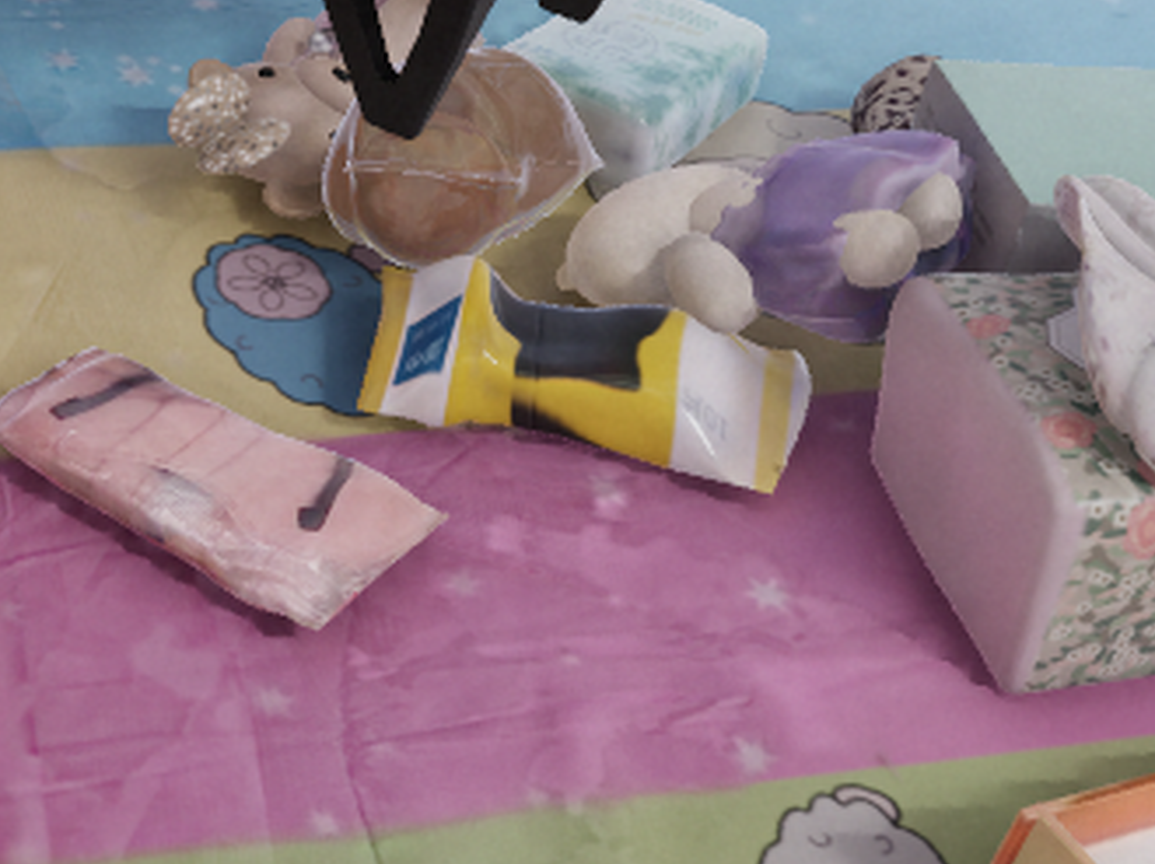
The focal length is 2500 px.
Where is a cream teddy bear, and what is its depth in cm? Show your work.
Location: (803, 236)
Endpoints: (570, 236), (973, 236)
Apparent size = 973 - 570 = 403 px
Real size ≈ 9.9 cm
Depth = focal length · real size / apparent size = 2500 · 9.9 / 403 = 61.4 cm
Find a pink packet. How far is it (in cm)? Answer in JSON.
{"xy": [204, 487], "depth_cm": 54.8}
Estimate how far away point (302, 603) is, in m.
0.531
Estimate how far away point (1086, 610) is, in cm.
52.7
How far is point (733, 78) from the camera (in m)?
0.714
